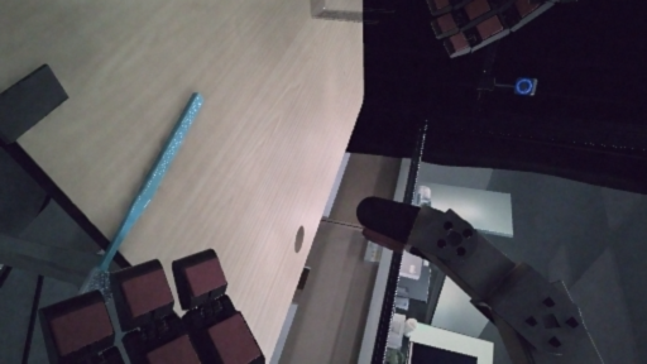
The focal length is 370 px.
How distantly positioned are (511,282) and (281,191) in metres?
0.430

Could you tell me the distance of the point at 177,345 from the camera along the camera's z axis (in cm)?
21.0

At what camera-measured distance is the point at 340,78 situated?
0.793 m

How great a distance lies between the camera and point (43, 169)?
20.3 centimetres

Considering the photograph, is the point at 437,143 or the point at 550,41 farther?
the point at 437,143

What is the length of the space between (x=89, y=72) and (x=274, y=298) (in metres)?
0.459

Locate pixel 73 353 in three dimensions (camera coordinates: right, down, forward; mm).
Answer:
(-121, 83, 181)

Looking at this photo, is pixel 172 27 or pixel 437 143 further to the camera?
pixel 437 143

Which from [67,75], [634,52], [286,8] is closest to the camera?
[67,75]

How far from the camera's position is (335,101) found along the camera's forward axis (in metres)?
0.781

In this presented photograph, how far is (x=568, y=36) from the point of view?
1609 millimetres

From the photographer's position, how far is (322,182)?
0.781m

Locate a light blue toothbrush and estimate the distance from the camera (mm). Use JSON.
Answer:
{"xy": [187, 118], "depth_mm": 305}

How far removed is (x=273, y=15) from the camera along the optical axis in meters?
0.443

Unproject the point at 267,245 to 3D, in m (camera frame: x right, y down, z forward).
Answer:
(-0.080, 0.091, 0.534)

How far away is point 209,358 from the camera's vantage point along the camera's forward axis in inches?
8.80

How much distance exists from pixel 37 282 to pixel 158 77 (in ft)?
2.816

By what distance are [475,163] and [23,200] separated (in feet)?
5.635
